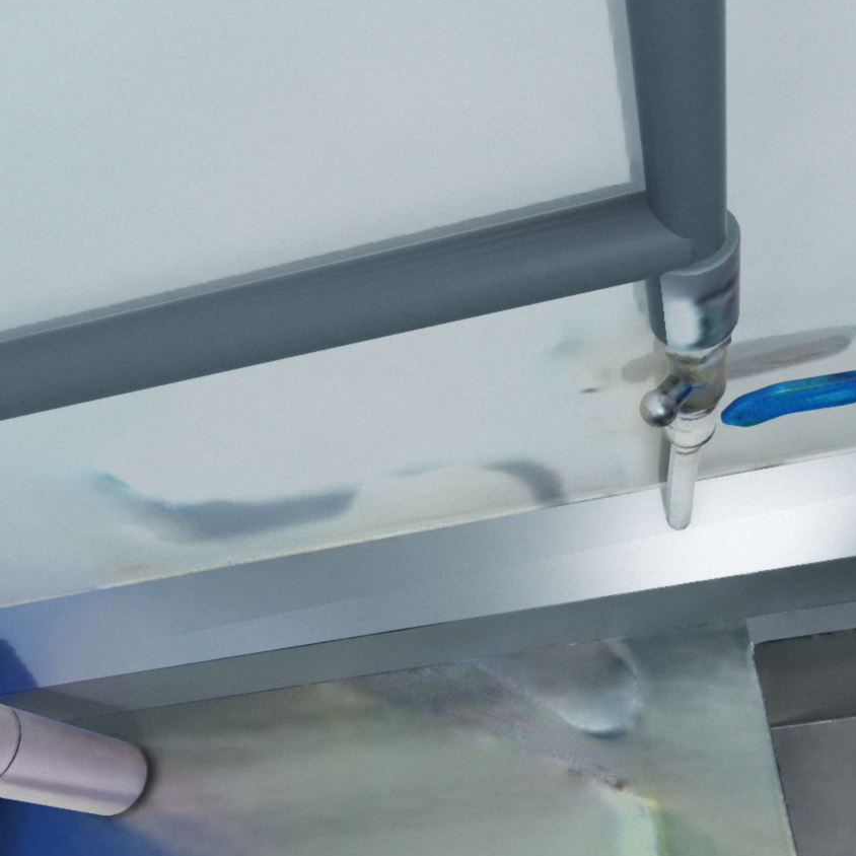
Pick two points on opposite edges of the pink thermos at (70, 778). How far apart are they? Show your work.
Physical span ≈ 6.3 cm
Edges: (65, 808), (79, 728)
Span in the image = √((79 − 65)² + (808 − 728)²) = 81 px
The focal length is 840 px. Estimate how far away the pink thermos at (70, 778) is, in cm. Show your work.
Distance = focal length × physical span ÷ span in the image = 840 × 6.3 ÷ 81 = 65.3 cm
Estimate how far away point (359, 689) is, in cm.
71.1
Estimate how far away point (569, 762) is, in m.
0.647
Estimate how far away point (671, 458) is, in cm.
47.3
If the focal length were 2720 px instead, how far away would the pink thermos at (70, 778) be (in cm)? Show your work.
Distance = focal length × physical span ÷ span in the image = 2720 × 6.3 ÷ 81 = 211.6 cm
